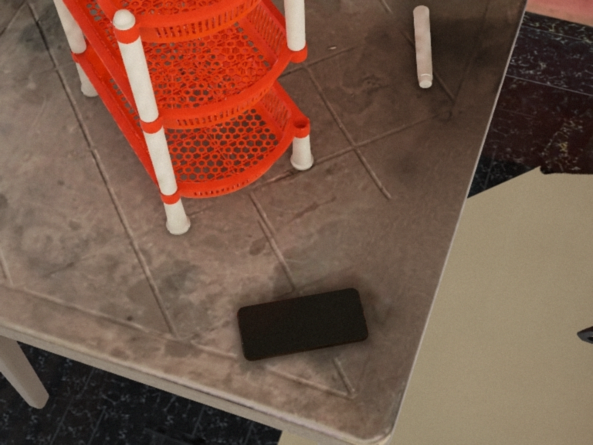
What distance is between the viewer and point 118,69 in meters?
1.17

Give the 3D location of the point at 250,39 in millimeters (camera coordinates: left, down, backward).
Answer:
(60, -238, -1262)

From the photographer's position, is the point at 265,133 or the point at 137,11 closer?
the point at 137,11

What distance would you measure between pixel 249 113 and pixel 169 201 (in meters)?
0.21

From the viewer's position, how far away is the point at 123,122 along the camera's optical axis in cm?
132.4

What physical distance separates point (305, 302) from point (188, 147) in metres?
0.29

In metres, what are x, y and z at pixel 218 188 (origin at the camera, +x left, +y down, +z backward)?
(0.101, -0.045, -1.267)

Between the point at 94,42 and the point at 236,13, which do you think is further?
the point at 94,42

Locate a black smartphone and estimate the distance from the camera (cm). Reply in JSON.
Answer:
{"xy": [259, 342], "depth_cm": 123.9}

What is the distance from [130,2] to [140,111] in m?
0.12

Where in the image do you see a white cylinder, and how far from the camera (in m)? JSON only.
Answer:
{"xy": [423, 14], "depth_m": 1.499}

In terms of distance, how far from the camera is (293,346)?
123.5 centimetres

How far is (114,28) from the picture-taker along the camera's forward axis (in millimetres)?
993

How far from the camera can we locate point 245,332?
1247 mm

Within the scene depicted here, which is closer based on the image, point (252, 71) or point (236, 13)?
point (236, 13)

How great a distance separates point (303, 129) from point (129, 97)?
0.26 m

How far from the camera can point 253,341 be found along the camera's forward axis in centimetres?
124.0

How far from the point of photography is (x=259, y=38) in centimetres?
125.6

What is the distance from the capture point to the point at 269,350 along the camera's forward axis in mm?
1233
